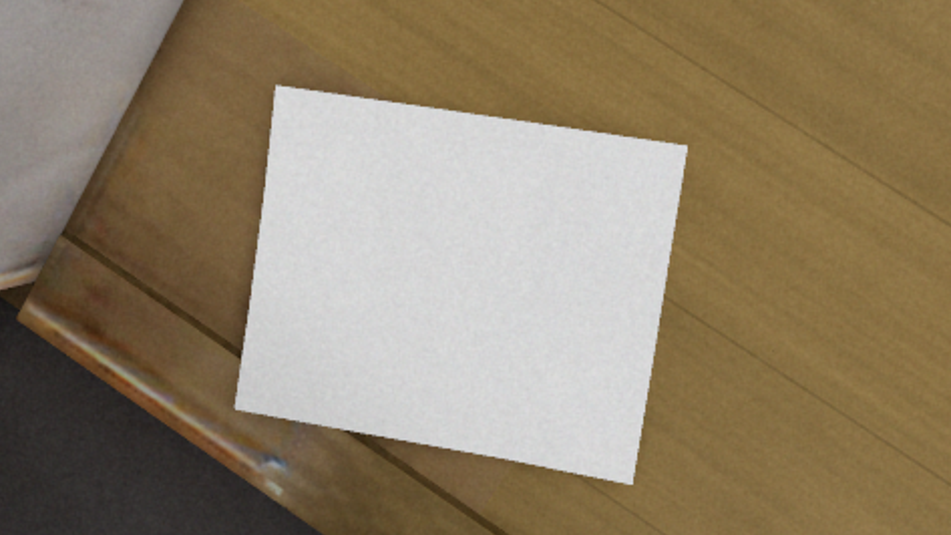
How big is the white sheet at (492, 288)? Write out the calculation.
Actual size ≈ 13.9 cm
Opposite edges: (257, 250), (659, 315)
Size in pixels = sqrt((659 - 257)^2 + (315 - 250)^2) = 407 px
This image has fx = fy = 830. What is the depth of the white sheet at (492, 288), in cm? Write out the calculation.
Depth = focal length * actual size / size in pixels = 830 * 13.9 / 407 = 28.3 cm
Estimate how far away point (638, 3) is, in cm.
26.6
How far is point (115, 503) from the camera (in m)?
0.255
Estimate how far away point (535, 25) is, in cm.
27.2
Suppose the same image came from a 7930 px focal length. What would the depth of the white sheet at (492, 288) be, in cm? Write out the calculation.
Depth = focal length * actual size / size in pixels = 7930 * 13.9 / 407 = 270.8 cm
